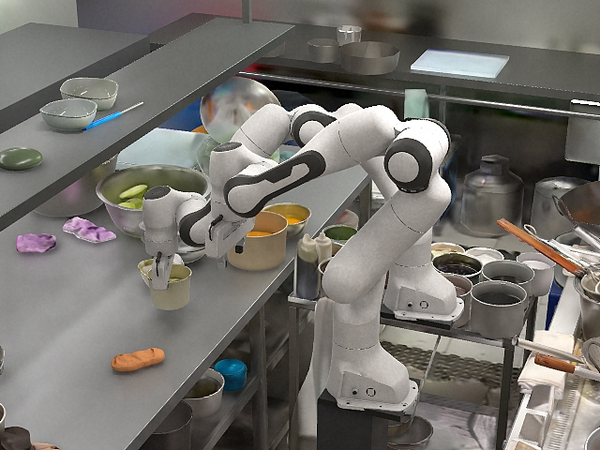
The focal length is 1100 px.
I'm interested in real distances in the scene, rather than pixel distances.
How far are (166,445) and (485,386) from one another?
174.9 centimetres

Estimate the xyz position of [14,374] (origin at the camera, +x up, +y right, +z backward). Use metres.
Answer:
(-0.387, -0.738, -2.854)

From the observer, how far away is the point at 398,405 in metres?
2.605

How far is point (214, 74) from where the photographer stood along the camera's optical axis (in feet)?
11.733

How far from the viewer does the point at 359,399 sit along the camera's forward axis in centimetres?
262.1

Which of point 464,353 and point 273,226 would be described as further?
point 464,353

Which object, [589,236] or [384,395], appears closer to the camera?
[384,395]

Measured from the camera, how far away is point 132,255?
11.465 feet

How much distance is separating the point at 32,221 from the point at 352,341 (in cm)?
158.9

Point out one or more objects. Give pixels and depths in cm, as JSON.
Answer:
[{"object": "crumpled purple scrap", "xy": [82, 228], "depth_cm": 361.3}, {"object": "metal utensil", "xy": [594, 243], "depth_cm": 348.7}, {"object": "strainer", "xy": [535, 244], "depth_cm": 331.7}, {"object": "bowl", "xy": [70, 114], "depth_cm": 316.5}]

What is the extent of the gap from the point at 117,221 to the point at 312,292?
704 mm

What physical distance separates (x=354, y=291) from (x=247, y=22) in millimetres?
1987

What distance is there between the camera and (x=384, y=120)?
92.70 inches

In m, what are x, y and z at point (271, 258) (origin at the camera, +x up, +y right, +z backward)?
(-0.102, -0.087, -3.371)

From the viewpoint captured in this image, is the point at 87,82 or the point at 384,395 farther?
the point at 87,82

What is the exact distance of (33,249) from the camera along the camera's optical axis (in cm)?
350.8

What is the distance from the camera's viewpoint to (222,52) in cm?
380.9

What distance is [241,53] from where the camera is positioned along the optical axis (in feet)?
12.463
